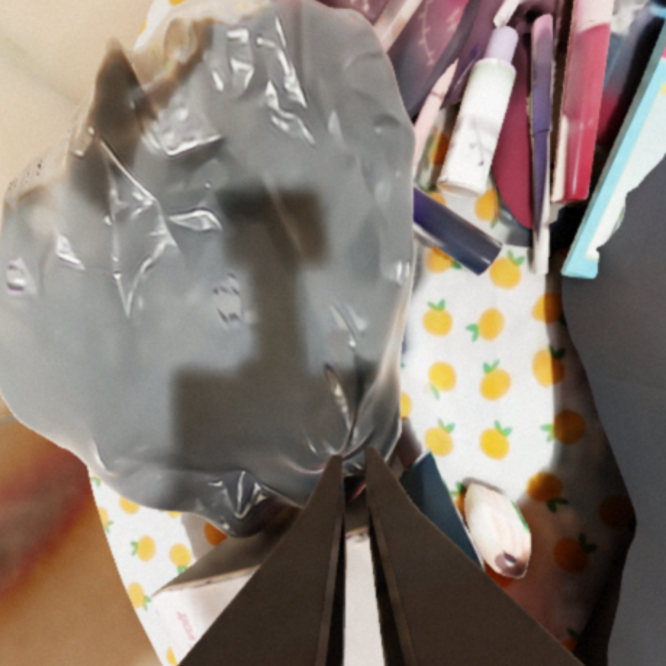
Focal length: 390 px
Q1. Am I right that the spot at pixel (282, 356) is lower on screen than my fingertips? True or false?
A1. False.

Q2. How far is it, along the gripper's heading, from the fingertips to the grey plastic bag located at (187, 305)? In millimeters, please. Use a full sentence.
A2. Measured along the approach axis, the fingertips are short of the grey plastic bag located at (187, 305) by 106 mm.

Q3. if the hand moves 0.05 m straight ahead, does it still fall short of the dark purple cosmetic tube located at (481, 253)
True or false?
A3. True.

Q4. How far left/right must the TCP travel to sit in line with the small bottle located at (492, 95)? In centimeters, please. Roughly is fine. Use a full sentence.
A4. Measured sideways from the fingers, the position of the small bottle located at (492, 95) is 7 cm to the right.

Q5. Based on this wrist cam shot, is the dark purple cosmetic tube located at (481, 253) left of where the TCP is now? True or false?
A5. False.

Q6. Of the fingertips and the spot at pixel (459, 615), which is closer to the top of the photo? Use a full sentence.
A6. The fingertips are nearer the top of the photo than the spot at pixel (459, 615).

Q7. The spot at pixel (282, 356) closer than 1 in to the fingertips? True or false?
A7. False.

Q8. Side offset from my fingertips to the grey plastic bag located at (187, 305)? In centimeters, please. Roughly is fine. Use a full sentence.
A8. I need to move sideways to line up with the grey plastic bag located at (187, 305), and the move is 8 cm to the left.

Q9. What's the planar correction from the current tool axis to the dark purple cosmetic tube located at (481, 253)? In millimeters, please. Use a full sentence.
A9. Aligning the claw with the dark purple cosmetic tube located at (481, 253) in the tool frame takes 72 mm to the right and 32 mm up.

